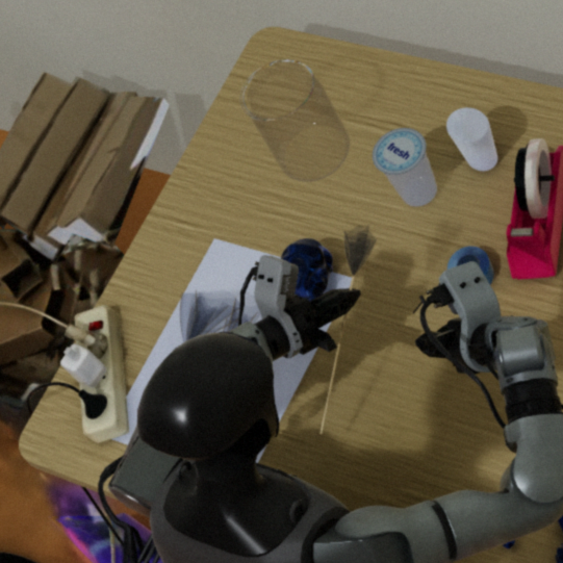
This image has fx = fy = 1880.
**Work out how far the cream power strip at [110, 428] is from the camera's viewpoint. Roughly is fine.**
2.4 m.

**how far between the pink tape dispenser at [541, 234] and the sealed plastic cup at [410, 153]
Roughly is fine.**
0.2 m.

**Camera-to-pink tape dispenser at [541, 234] range? Roughly is fine.**
2.3 m.

